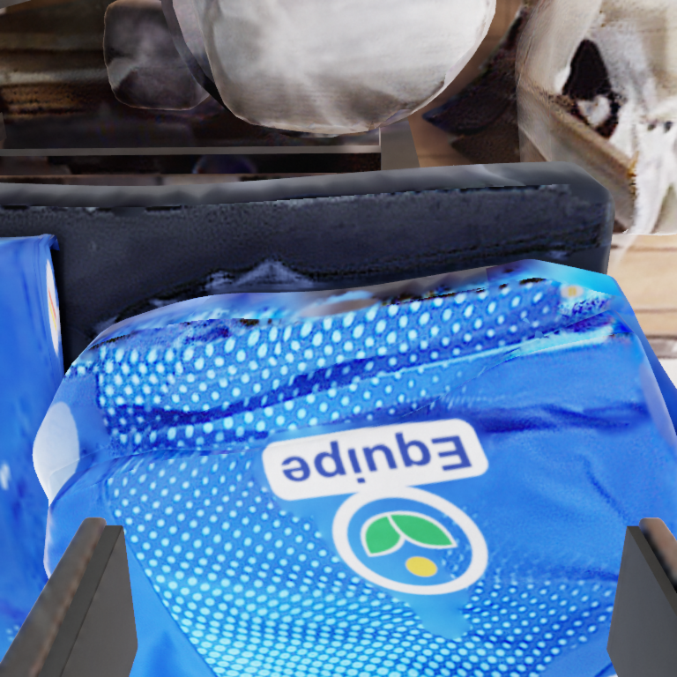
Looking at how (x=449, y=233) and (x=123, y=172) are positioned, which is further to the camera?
(x=123, y=172)

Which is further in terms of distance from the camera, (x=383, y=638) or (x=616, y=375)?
(x=383, y=638)

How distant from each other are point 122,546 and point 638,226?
83.4cm

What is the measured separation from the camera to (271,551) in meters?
0.327

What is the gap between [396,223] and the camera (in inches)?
14.17

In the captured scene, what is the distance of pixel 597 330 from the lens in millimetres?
312

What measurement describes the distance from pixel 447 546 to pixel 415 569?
17 mm

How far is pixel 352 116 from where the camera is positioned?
81.6 centimetres

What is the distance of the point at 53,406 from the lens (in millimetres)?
362

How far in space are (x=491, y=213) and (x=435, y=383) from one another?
0.084 m

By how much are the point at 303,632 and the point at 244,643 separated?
0.086ft

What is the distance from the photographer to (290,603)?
13.14 inches

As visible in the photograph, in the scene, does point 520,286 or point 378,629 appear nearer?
point 520,286

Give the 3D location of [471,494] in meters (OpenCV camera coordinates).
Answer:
(0.051, 0.060, 0.313)

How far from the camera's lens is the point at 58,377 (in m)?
0.391

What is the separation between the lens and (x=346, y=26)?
29.72 inches

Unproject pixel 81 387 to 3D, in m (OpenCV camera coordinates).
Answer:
(-0.112, 0.021, 0.352)
